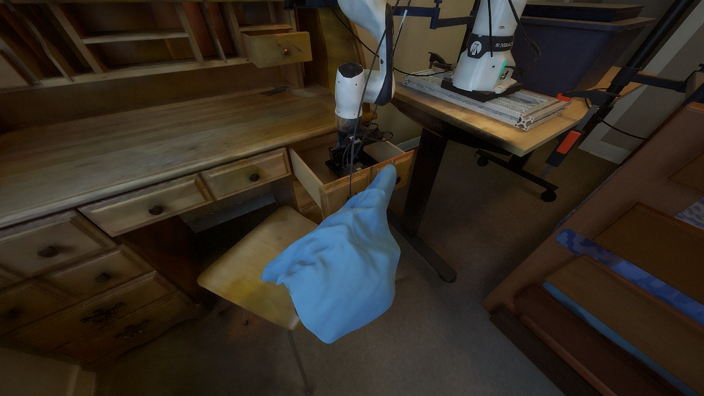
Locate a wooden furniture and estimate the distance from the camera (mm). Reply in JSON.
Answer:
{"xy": [51, 285], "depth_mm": 601}

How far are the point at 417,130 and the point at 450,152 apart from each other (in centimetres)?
37.9

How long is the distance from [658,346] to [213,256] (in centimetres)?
171.6

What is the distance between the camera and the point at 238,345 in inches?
36.89

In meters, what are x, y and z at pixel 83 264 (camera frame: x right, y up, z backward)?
(-0.751, -0.186, -0.610)

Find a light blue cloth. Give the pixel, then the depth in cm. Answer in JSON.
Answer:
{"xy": [333, 289], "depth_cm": 30.1}

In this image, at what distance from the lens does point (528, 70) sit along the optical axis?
840 mm

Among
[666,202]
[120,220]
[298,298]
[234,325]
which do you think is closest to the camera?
[298,298]

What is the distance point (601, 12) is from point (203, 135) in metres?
1.32

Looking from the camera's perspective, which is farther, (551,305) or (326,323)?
(551,305)

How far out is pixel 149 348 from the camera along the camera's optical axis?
0.93 meters

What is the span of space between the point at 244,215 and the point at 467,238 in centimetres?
145.6

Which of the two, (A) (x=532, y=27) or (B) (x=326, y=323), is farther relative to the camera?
(A) (x=532, y=27)

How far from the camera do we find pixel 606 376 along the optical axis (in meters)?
0.68

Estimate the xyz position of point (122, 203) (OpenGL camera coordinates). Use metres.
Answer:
(-0.594, -0.015, -0.565)

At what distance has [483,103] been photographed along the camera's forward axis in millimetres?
683

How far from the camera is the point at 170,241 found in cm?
95.2

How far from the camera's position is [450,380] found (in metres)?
0.86

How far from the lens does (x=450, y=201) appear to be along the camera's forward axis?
1591 millimetres
